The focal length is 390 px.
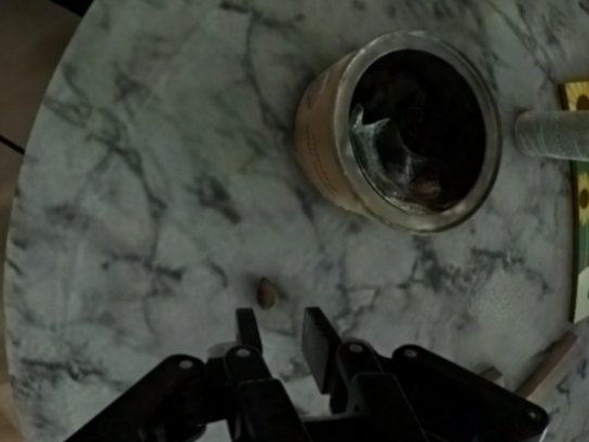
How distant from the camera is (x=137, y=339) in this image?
206 mm

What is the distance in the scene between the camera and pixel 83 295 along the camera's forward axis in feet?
0.64

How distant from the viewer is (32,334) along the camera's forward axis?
19.0 centimetres

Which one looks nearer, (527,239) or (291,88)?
(291,88)

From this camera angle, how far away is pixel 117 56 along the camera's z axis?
180 mm

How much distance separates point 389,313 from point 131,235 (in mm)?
161

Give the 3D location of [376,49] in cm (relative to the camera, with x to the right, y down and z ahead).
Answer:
(3.5, -6.9, 14.8)

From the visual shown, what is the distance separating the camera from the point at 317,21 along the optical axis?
201mm

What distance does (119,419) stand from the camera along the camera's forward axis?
0.258ft

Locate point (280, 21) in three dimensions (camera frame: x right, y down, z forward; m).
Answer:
(-0.002, -0.108, 0.197)

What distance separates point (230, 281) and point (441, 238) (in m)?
0.13

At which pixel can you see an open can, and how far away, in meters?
(442, 138), 0.205 meters

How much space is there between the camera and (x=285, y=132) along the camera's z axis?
0.679ft

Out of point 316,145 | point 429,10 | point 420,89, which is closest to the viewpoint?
point 316,145

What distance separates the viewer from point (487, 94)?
0.16 metres

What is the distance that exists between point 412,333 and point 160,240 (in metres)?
0.17

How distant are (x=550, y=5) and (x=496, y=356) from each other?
0.27m

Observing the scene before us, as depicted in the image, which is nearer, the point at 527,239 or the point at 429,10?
the point at 429,10
